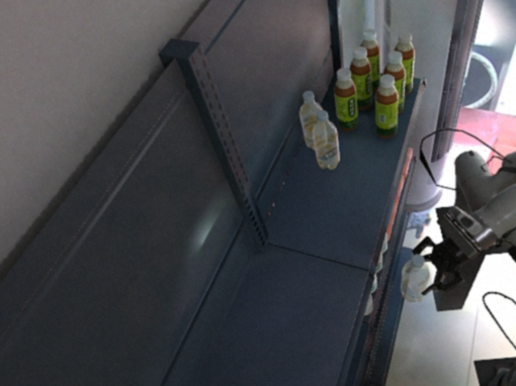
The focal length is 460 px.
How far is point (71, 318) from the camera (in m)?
0.61
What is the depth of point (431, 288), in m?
1.13
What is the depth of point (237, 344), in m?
1.05
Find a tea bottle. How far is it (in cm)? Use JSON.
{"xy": [389, 112], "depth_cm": 127.4}
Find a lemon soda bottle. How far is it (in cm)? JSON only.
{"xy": [419, 283], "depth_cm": 108.8}
